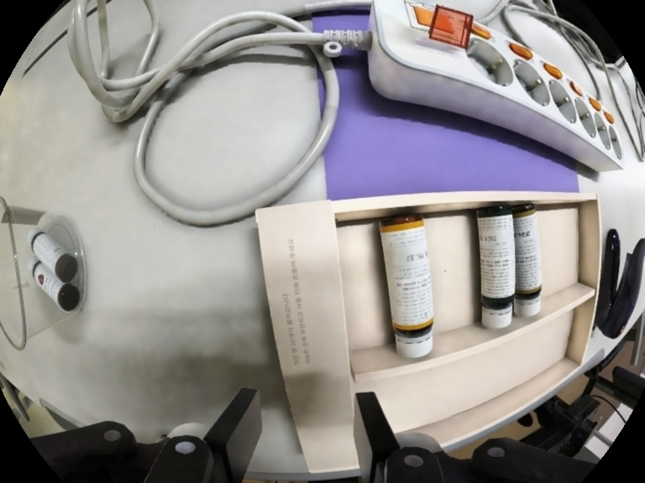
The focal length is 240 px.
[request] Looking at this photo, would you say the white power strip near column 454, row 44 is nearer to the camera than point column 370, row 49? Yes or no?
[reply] Yes.
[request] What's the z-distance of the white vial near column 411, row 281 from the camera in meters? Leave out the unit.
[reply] 0.114
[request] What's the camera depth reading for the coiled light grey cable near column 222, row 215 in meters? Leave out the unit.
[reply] 0.128
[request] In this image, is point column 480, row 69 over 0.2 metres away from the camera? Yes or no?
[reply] No.
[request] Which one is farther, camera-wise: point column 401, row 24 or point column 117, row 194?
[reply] point column 117, row 194
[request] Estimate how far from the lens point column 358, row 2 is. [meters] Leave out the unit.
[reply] 0.118
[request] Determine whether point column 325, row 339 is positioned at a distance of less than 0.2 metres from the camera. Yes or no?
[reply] Yes.
